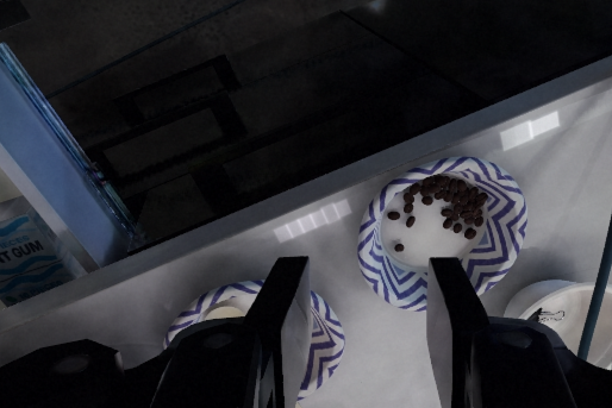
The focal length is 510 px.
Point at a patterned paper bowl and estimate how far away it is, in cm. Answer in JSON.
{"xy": [412, 263], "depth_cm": 47.3}
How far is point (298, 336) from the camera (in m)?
0.097
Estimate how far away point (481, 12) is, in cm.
72.2
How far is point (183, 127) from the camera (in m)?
0.742
